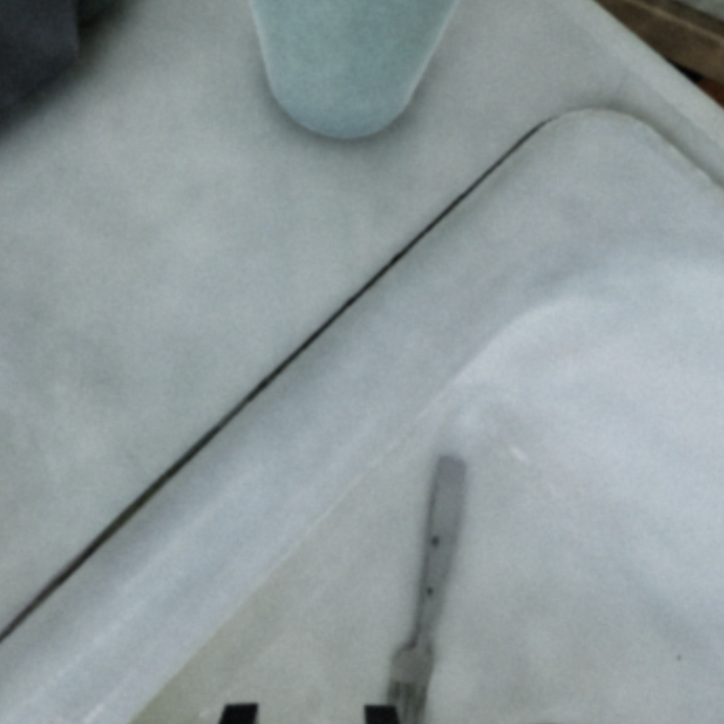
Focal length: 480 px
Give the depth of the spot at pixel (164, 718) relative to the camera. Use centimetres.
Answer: Around 30 cm.
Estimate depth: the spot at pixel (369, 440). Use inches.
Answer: The spot at pixel (369, 440) sits about 6 in away.
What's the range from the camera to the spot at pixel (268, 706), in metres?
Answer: About 0.31 m.
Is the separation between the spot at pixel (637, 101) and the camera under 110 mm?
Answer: no
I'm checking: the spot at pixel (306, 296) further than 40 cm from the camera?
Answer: no
